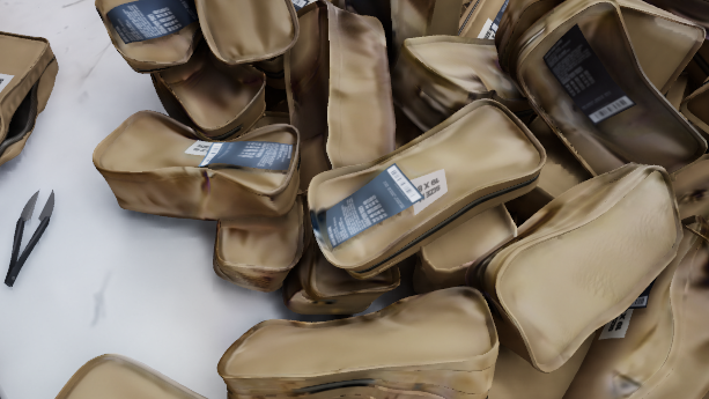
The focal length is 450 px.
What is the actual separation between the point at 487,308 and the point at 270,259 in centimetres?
18.3

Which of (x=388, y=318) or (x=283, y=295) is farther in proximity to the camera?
(x=283, y=295)

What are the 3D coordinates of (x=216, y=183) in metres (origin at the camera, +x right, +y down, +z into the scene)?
(-0.120, -0.014, 0.392)

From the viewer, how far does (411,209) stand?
13.50 inches

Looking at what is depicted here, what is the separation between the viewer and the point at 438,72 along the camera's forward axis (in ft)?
1.286

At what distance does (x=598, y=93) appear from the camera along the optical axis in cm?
36.3

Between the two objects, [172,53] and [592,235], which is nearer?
[592,235]

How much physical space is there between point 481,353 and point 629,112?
0.783ft

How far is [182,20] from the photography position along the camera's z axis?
0.428 metres

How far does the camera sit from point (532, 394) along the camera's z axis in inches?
13.53

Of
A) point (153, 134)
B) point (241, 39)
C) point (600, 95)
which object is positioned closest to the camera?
point (600, 95)

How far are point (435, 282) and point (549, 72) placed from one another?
20.0cm

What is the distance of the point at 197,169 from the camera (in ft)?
1.286

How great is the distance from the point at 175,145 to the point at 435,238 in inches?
10.41

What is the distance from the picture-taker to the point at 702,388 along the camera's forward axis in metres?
0.293

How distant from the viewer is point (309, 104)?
1.412 feet

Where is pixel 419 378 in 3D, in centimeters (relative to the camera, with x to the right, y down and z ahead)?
(4.0, 11.0, 27.6)
